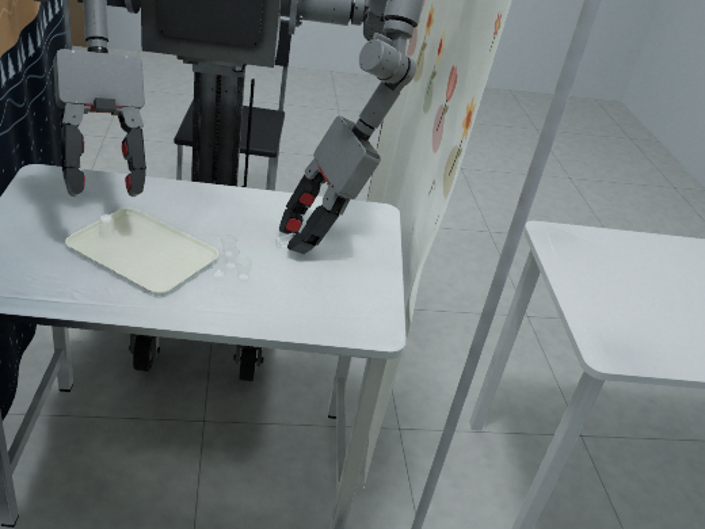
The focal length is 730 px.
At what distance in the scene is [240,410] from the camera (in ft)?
7.363

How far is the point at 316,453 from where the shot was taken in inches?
84.79

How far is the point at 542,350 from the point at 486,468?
654 mm

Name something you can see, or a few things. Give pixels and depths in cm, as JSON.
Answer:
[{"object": "cream serving tray", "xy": [153, 266], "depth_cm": 154.7}]

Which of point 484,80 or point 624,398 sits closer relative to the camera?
point 484,80

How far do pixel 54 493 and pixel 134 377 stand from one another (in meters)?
0.461

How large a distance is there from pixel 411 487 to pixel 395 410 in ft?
0.976

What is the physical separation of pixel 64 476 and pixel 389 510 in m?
0.889

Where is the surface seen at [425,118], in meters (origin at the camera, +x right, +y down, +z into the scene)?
(0.187, -0.376, 1.898)

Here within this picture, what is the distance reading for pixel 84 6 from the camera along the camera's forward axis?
1536 mm

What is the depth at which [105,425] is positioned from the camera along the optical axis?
6.939 feet

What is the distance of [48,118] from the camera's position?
2.098m

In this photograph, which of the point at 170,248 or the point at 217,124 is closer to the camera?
the point at 170,248

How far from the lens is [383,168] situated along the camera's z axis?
97.78 inches

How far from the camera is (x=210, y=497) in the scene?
1.975 m

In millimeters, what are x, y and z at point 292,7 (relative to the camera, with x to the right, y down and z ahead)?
(-140, -595, 1695)

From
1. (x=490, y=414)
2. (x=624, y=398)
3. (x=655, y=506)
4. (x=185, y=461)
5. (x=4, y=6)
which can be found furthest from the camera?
(x=624, y=398)

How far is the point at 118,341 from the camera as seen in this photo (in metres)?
2.406
